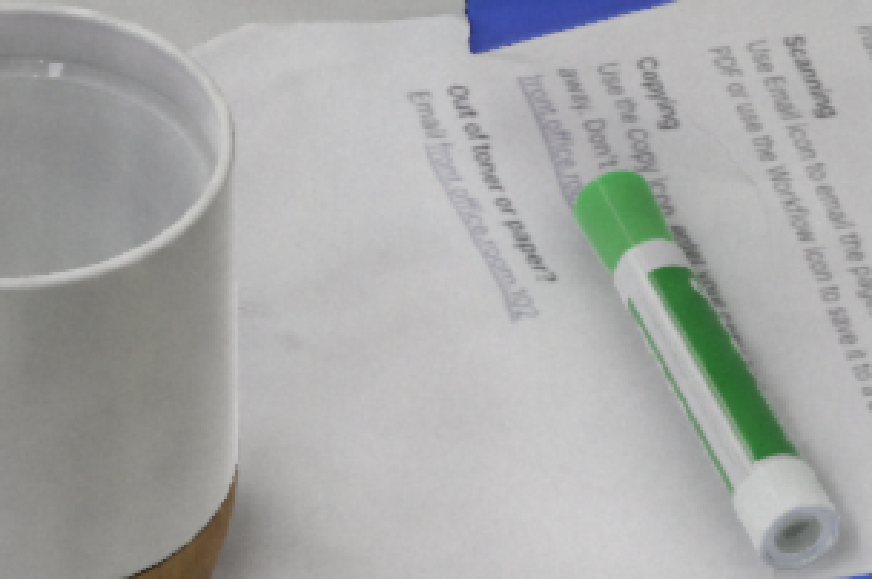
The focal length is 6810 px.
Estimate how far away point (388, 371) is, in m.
1.47
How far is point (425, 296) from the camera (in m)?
1.48
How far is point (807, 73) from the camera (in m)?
1.55
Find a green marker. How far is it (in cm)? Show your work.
Position in the image: (718, 396)
Edge pixels: (690, 424), (760, 384)
Size in pixels = √((760 - 690)² + (424 - 384)²) = 81 px
Real size ≈ 1.7 cm
Depth = focal length · real size / size in pixels = 6810 · 1.7 / 81 = 142.9 cm
